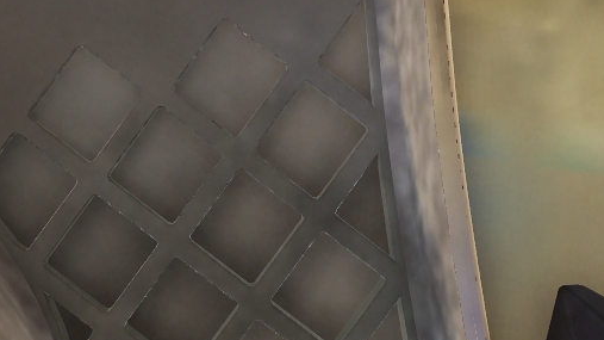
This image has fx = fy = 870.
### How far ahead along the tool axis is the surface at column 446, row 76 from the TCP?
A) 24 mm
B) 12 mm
B

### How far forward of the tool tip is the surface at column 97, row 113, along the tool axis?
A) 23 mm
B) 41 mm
A

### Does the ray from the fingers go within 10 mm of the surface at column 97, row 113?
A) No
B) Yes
A

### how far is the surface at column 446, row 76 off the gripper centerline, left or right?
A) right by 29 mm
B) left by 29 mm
A

